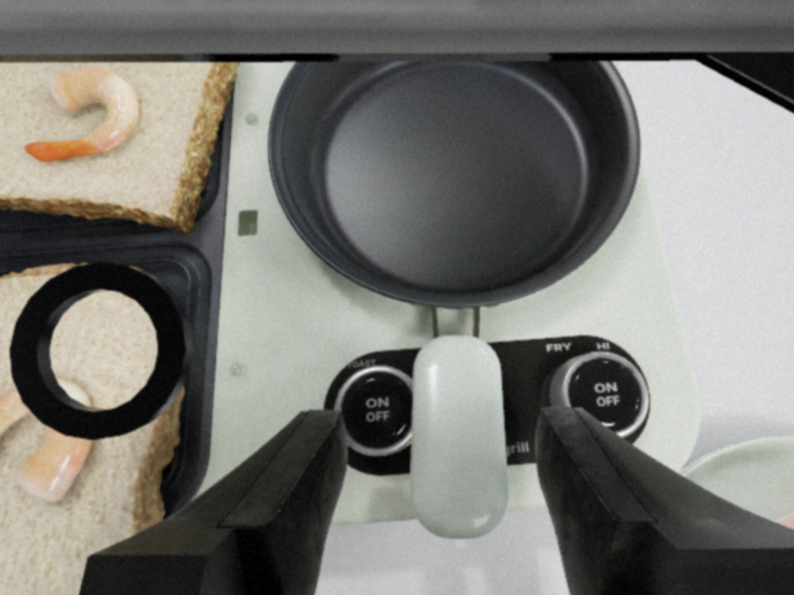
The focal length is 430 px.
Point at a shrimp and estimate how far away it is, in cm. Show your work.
Location: (57, 455)
Opposite edges: (35, 452), (75, 476)
Span in pixels = sqrt((75 - 35)**2 + (476 - 452)**2) = 47 px
Actual span ~ 1.6 cm
Depth = focal length * actual span / span in pixels = 430 * 1.6 / 47 = 14.6 cm
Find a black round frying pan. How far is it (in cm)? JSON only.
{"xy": [498, 184], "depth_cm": 21.5}
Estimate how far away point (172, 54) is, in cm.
1.6
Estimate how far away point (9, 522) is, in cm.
14.9
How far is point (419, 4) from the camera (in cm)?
1.5
